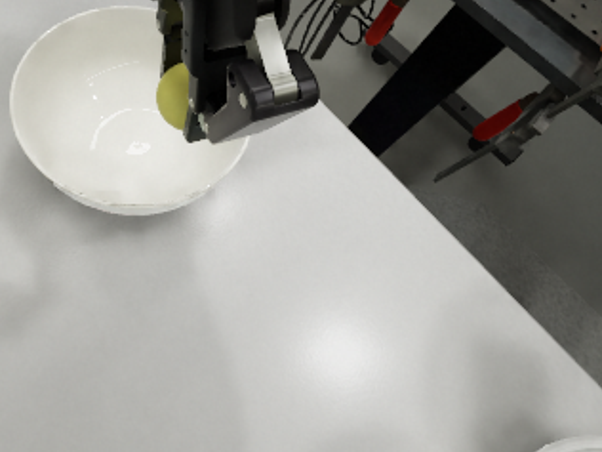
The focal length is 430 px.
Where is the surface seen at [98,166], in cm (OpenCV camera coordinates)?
(-17.2, -5.1, 32.0)

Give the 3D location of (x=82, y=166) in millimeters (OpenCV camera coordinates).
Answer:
(-181, -50, 310)

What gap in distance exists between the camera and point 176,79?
0.217 meters

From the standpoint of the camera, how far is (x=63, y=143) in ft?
0.999

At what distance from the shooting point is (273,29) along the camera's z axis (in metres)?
0.146

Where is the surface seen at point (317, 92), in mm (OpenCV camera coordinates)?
(1, -49, 153)

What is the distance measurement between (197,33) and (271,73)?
0.039 metres

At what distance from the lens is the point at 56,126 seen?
302 millimetres

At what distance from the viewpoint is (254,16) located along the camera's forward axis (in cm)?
13.7

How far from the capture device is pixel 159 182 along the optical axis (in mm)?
335

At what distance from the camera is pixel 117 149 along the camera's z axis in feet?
1.093

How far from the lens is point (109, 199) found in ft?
0.996

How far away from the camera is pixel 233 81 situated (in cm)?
15.1
